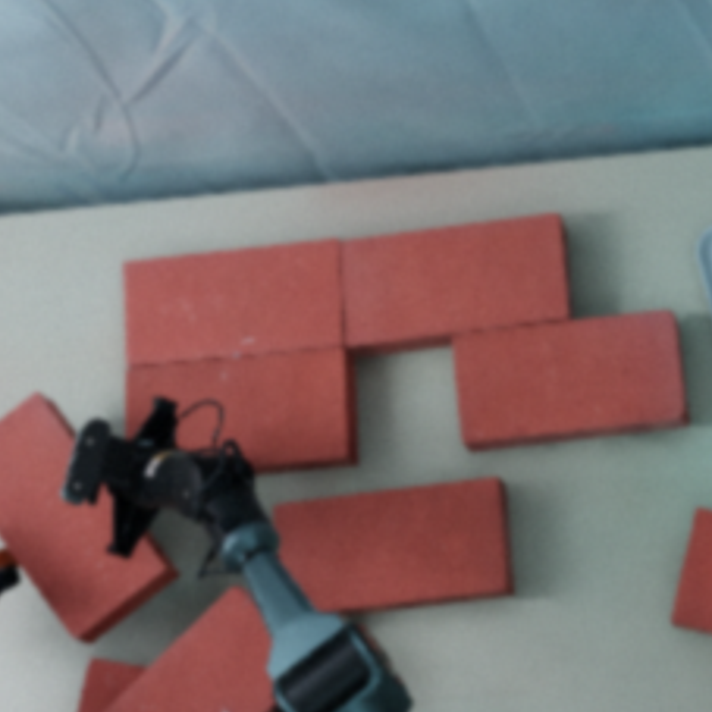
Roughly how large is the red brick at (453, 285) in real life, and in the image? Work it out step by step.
Actual span: about 24.5 cm
Endpoints: (342, 300), (570, 270)
Span in pixels = sqrt((570 - 342)^2 + (300 - 270)^2) = 230 px
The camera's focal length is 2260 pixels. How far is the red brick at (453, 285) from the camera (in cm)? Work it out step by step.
Distance from the camera = focal length * actual span / span in pixels = 2260 * 24.5 / 230 = 240.7 cm
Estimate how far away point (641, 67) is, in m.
2.290
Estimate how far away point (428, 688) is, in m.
2.344
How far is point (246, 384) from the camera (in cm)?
239.0
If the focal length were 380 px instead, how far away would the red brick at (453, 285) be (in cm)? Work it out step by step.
Distance from the camera = focal length * actual span / span in pixels = 380 * 24.5 / 230 = 40.5 cm
